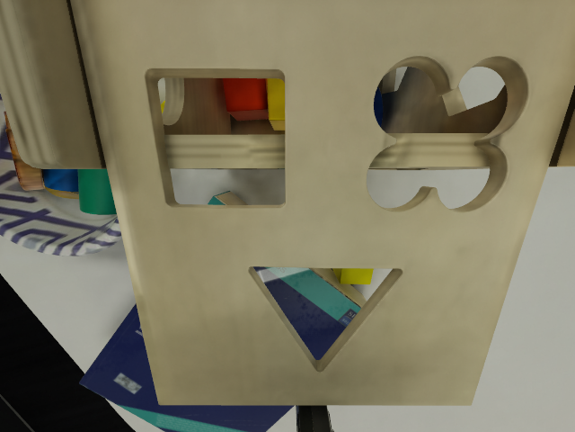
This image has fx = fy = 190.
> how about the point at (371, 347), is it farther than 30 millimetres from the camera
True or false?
True.
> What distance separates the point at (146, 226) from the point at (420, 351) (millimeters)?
~101 millimetres.
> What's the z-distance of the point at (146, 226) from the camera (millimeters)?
~56 millimetres.
